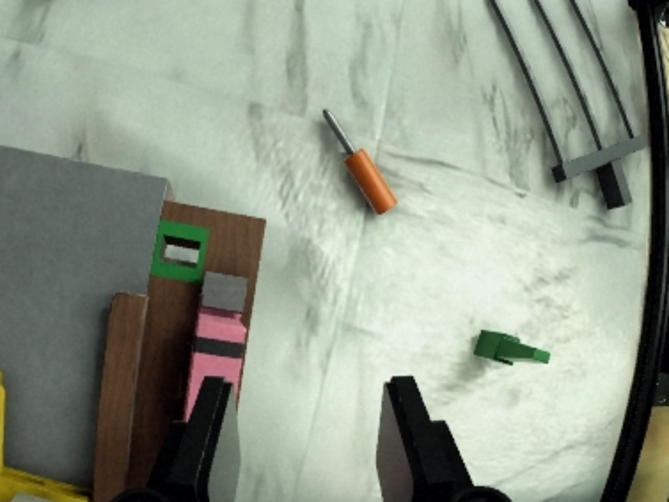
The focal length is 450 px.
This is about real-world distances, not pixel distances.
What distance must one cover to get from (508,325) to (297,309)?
0.541 ft

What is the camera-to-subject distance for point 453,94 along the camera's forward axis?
1.074 ft

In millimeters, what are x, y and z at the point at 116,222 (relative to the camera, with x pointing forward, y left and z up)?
(178, 93, 10)

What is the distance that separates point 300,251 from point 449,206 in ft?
0.374

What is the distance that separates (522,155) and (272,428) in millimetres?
278

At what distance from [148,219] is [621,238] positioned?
405 millimetres

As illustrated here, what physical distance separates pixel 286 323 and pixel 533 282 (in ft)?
0.647

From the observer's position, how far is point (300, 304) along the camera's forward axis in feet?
0.936

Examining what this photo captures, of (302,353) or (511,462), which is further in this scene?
(511,462)

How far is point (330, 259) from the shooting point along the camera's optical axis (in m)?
0.292

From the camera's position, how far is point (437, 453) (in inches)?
3.23

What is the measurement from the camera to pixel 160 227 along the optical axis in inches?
7.23

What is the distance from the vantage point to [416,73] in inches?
12.55

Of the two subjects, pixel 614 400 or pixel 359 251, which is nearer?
pixel 359 251

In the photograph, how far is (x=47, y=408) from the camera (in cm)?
16.5

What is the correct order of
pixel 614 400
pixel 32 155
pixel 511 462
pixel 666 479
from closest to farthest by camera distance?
pixel 32 155 < pixel 511 462 < pixel 614 400 < pixel 666 479

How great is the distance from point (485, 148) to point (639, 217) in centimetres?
20.6

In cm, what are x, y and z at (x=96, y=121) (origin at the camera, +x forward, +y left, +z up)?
(25.1, 15.1, 7.9)

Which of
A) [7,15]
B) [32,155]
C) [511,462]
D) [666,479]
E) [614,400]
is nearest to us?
[32,155]

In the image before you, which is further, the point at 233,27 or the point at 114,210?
the point at 233,27

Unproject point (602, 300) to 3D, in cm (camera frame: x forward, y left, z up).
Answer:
(36.5, -24.3, -5.2)

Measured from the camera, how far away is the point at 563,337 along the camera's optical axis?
1.143 feet

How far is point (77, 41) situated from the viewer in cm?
24.7
